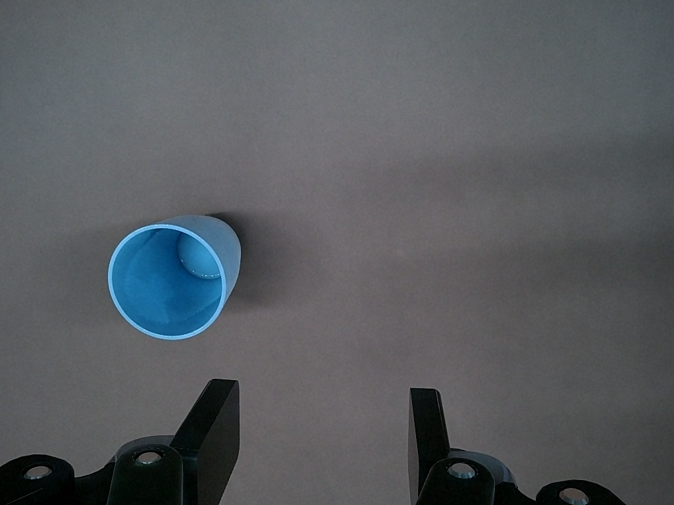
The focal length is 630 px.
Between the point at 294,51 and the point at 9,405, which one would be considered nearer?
the point at 294,51

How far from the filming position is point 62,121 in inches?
19.68

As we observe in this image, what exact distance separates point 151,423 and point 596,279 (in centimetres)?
39.3

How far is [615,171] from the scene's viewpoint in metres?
0.48

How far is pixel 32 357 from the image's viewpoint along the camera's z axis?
547 millimetres

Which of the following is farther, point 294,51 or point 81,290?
point 81,290

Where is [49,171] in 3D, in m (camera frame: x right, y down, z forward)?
(-0.232, -0.066, 0.510)

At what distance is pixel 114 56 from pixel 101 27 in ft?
0.07

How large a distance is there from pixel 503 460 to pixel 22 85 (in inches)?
19.67

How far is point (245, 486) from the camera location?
1.843ft

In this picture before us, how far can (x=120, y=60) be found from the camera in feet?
1.60

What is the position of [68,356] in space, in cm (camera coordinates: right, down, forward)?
(-23.2, 9.0, 54.4)

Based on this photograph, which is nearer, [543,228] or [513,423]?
[543,228]

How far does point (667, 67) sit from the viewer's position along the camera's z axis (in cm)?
46.4

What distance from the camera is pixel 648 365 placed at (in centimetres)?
51.5

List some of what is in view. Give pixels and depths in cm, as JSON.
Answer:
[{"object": "blue cup", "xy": [164, 296], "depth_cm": 47.1}]

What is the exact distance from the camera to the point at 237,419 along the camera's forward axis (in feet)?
0.53

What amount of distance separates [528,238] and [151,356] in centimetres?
32.8
